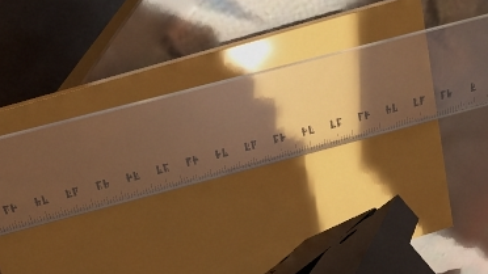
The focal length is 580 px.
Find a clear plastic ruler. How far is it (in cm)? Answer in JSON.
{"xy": [17, 176], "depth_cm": 16.9}
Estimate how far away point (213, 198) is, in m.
0.183
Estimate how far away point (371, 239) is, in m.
0.077
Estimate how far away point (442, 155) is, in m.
0.192
